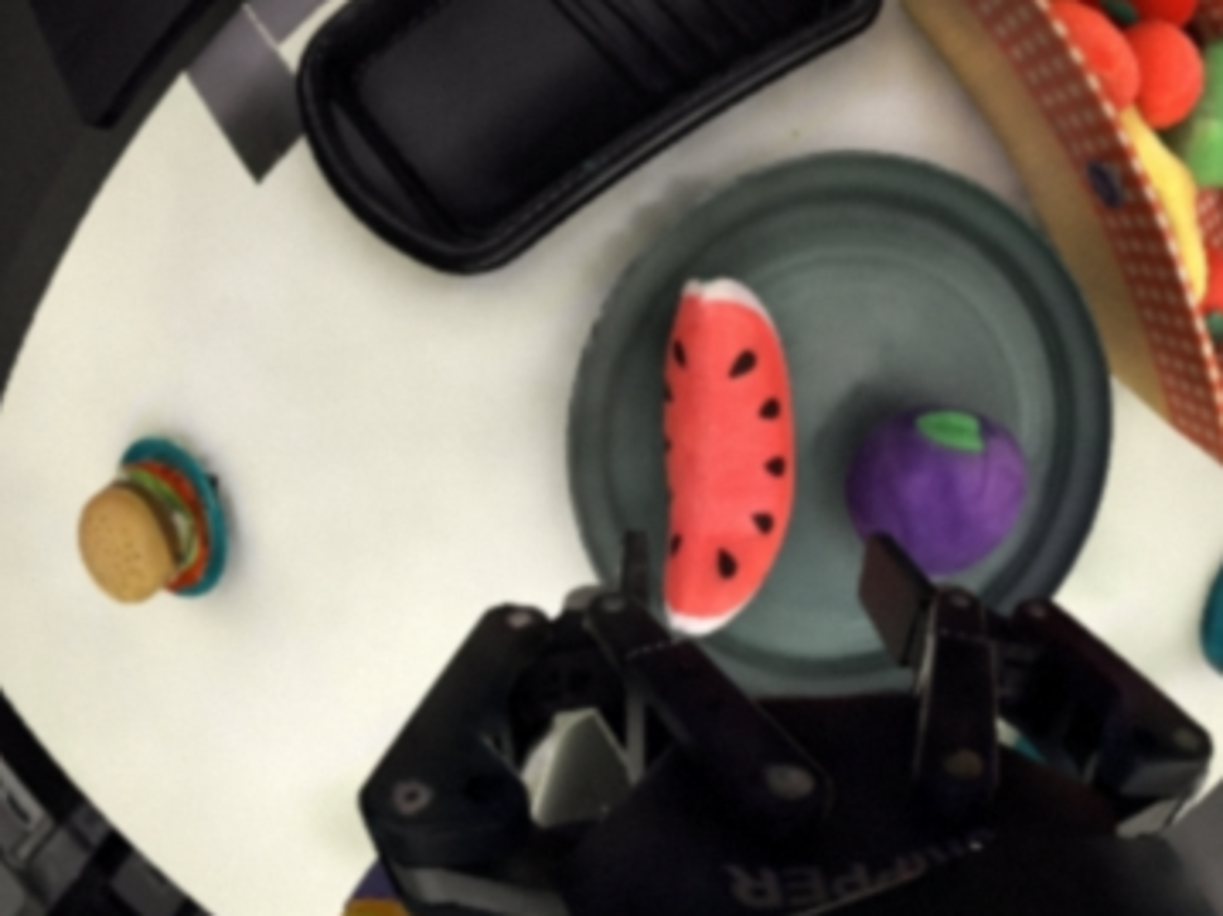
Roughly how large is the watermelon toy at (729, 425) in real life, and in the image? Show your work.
Real size ≈ 12.8 cm
Endpoints: (729, 280), (729, 619)
Apparent size = 619 - 280 = 339 px
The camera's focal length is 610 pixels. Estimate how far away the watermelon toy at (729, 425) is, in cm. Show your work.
Distance = focal length × real size / apparent size = 610 × 12.8 / 339 = 23.0 cm
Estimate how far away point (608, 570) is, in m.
0.259
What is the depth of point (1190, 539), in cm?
28.7
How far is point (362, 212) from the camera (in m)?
0.214
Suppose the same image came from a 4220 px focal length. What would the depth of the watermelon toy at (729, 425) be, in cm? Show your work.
Distance = focal length × real size / apparent size = 4220 × 12.8 / 339 = 159.3 cm
